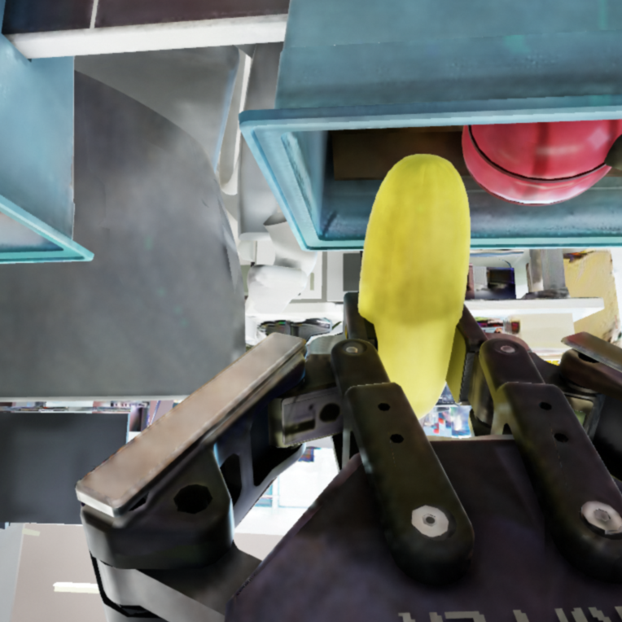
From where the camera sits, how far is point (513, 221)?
187mm

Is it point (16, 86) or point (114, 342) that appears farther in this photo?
point (114, 342)

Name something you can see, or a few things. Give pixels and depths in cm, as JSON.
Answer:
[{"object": "yellow rounded cylinder", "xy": [405, 222], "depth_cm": 12.3}]

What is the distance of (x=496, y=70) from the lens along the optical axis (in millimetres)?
108

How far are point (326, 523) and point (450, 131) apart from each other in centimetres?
16.0

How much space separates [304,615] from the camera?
2.61 inches

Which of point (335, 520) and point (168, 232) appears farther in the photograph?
point (168, 232)

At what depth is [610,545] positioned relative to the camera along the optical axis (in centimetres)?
6.8

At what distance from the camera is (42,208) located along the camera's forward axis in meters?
0.192

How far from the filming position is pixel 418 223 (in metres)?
0.122

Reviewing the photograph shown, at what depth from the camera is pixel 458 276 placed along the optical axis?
132 millimetres

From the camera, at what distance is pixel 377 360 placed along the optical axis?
0.118 m

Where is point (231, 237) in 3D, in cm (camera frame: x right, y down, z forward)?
(-8.1, -7.7, 50.6)

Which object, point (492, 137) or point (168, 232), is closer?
point (492, 137)

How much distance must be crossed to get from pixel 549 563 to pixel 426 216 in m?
0.078

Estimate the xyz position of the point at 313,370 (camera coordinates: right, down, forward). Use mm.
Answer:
(1, 15, 126)

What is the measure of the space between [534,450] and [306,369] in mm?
58

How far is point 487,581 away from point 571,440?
0.032 m
